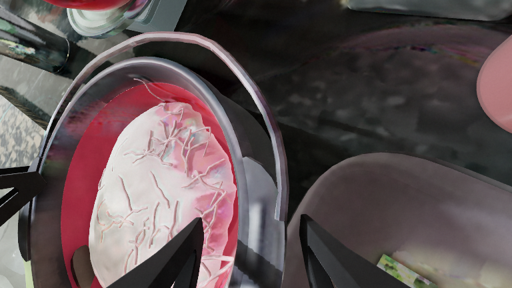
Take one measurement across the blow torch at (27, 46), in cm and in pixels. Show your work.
Physical size ≈ 6.9 cm
Opposite edges: (20, 61), (38, 25)
Apparent size = √((38 − 20)² + (61 − 25)²) = 40 px
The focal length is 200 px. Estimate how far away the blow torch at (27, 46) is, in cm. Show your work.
Distance = focal length × physical size ÷ apparent size = 200 × 6.9 ÷ 40 = 34.5 cm
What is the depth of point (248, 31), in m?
0.241
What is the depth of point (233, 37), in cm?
24.8
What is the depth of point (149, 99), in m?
0.187
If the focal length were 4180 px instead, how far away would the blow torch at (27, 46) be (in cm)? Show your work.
Distance = focal length × physical size ÷ apparent size = 4180 × 6.9 ÷ 40 = 721.0 cm
